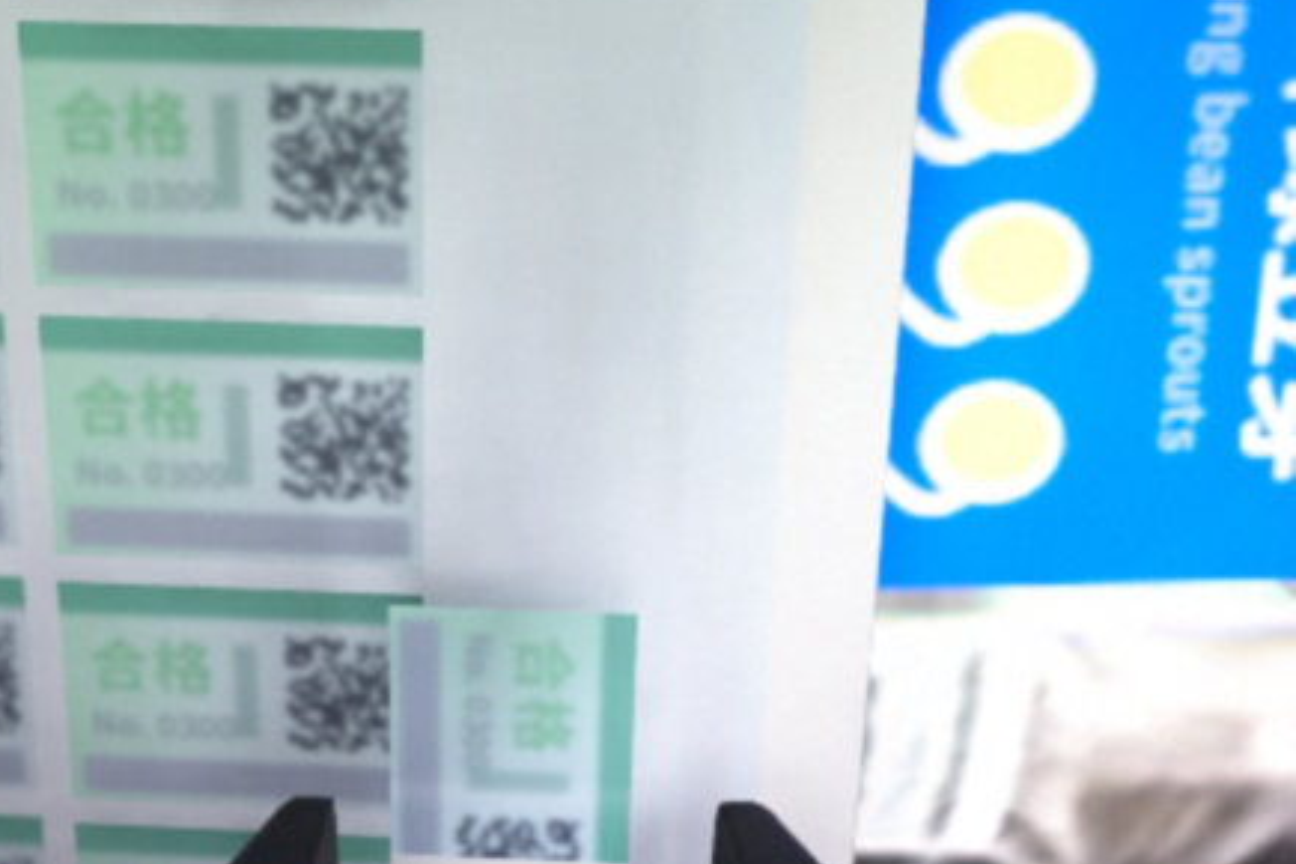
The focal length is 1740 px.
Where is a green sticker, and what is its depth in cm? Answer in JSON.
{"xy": [493, 853], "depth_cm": 12.6}
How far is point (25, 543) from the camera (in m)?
0.123
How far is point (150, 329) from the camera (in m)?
0.117
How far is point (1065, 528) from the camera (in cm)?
12.5
